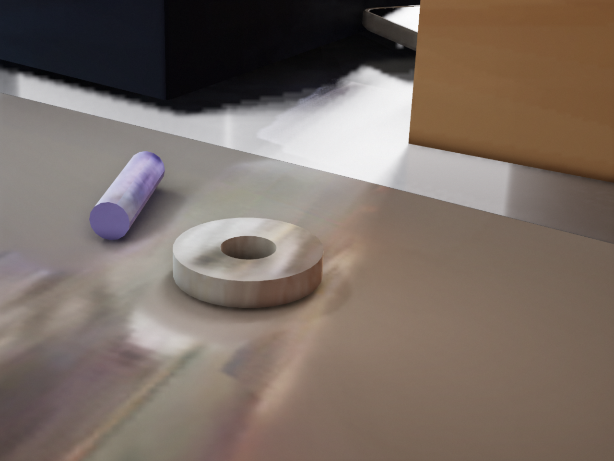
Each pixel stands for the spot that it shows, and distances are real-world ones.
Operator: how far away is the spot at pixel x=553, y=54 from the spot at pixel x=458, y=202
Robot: 7.3 centimetres
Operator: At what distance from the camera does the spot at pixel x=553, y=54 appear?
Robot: 43.1 centimetres
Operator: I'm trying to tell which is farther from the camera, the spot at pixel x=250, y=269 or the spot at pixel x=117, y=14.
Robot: the spot at pixel x=117, y=14
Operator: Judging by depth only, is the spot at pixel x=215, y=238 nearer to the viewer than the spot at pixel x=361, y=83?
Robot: yes
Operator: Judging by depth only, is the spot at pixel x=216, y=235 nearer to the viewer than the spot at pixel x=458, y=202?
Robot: yes
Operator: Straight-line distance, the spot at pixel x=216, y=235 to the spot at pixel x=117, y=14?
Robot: 17.7 centimetres
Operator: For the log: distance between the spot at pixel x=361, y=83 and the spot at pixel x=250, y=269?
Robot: 24.3 centimetres
